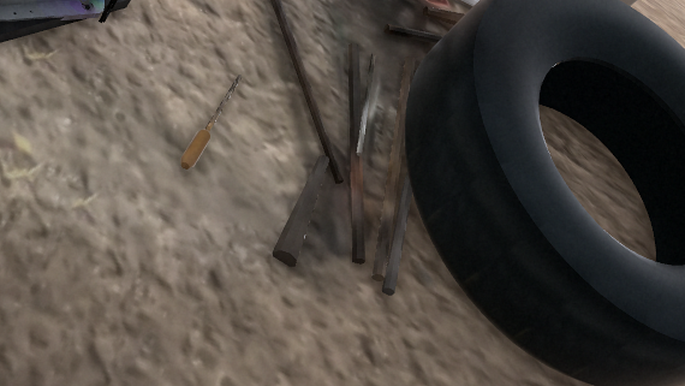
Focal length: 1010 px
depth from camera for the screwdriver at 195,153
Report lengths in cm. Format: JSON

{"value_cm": 128}

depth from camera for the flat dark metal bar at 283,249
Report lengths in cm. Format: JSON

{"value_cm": 128}

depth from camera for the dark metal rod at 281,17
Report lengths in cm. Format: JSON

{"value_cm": 150}

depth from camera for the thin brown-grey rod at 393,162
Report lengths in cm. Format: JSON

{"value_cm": 147}

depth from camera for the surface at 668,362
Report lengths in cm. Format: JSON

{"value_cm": 136}

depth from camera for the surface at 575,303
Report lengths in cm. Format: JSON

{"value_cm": 131}

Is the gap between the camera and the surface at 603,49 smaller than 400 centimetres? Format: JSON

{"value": true}

